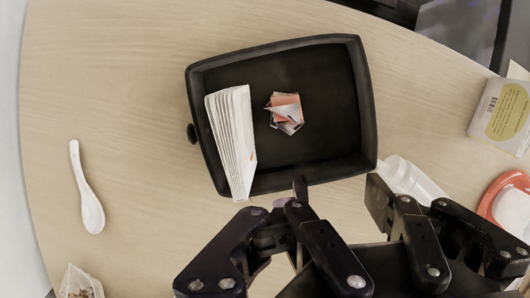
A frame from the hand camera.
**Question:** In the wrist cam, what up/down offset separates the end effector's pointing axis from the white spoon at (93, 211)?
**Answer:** 4.4 in down.

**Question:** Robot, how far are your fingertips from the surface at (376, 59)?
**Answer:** 7.7 in.

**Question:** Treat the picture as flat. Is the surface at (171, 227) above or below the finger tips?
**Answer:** Below.

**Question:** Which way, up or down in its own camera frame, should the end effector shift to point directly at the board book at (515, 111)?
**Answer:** Up.

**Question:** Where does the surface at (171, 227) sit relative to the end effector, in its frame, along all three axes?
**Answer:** 7.4 in left; 5.2 in down; 6.2 in forward.

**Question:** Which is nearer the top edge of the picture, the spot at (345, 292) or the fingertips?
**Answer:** The fingertips.

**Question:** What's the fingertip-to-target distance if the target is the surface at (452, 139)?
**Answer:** 9.8 in.

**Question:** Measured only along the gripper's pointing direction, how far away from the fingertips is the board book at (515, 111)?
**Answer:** 3.3 in.

